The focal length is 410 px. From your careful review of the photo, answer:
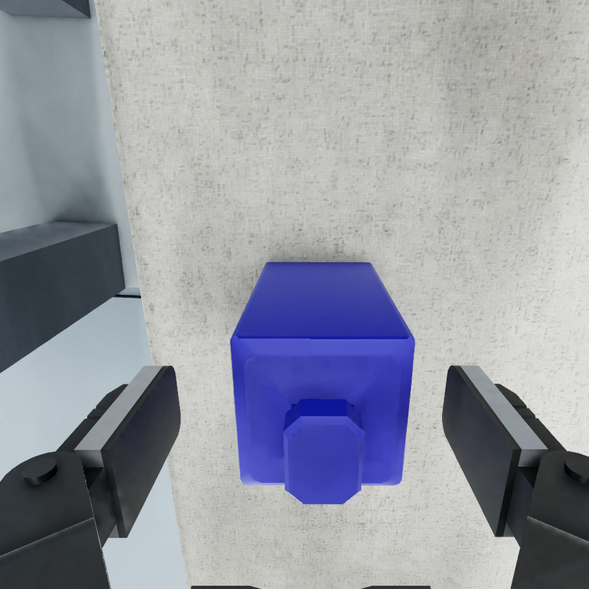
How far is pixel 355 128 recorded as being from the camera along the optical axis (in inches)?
6.02

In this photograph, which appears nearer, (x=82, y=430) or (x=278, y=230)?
(x=82, y=430)

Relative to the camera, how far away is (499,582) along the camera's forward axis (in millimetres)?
220

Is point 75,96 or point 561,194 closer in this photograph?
point 561,194

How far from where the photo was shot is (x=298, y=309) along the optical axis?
0.373 feet

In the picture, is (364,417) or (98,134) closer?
(364,417)

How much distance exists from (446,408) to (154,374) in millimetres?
79

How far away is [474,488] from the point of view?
91 millimetres

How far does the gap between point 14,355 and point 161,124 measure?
1.830ft

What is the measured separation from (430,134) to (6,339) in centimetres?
60.9

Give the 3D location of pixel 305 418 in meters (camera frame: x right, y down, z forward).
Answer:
(0.002, 0.026, 0.083)

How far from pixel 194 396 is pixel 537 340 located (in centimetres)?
15.8

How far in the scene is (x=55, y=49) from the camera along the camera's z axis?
78.0 cm

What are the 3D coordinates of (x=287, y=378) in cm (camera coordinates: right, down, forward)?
(-0.2, 2.0, 9.6)

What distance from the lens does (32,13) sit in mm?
746

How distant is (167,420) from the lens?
10.8 cm

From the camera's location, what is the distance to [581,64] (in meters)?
0.143

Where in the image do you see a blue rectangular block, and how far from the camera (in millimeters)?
(301, 433), 83 millimeters
